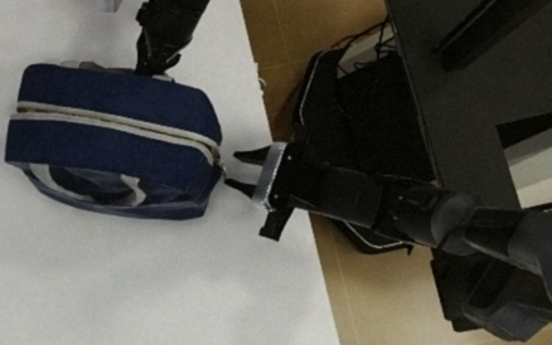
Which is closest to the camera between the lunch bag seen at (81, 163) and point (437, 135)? lunch bag seen at (81, 163)
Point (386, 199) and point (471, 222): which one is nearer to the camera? point (471, 222)
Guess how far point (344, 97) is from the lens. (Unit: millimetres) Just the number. 1447
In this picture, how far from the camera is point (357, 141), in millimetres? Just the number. 1432
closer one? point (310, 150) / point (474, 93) point (310, 150)
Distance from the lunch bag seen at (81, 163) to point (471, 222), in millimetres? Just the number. 373
